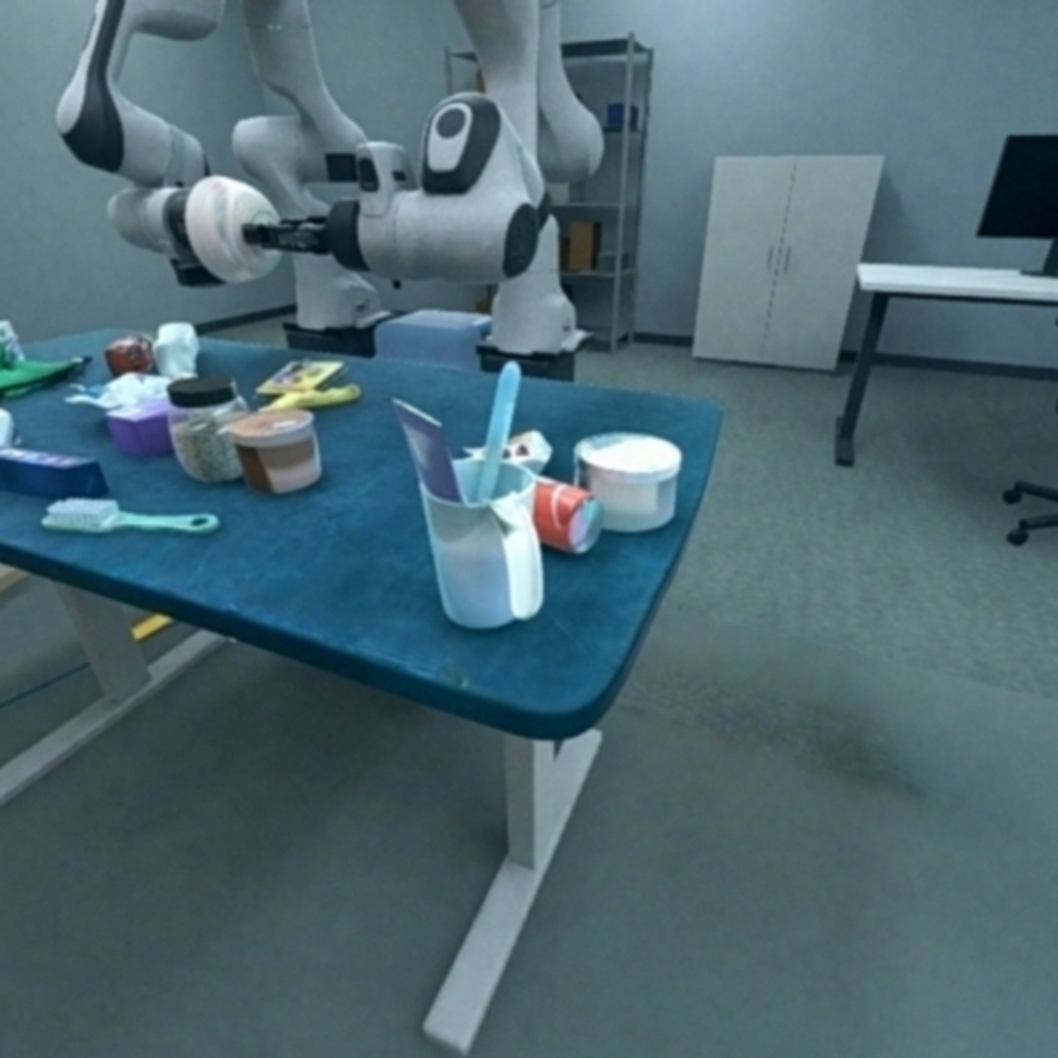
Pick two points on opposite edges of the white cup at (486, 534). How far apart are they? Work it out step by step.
Actual size: about 12.4 cm
Endpoints: (472, 458), (504, 624)
Size in the image = sqrt((504 - 472)^2 + (624 - 458)^2) = 169 px
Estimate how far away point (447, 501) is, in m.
0.392
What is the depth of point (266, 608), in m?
0.470
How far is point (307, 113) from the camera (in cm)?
114.0
